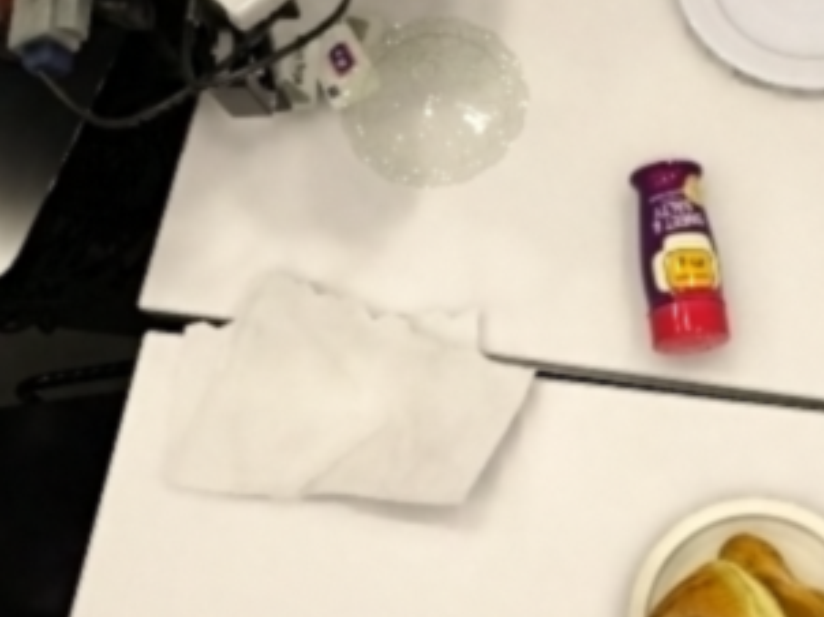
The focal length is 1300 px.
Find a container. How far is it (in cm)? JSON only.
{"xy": [675, 208], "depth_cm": 80.7}
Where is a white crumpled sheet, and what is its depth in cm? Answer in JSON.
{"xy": [323, 410], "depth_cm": 81.7}
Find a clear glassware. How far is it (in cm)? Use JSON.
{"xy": [427, 132], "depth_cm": 86.2}
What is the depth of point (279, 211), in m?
0.874
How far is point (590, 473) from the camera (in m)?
0.800
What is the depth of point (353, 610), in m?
0.779
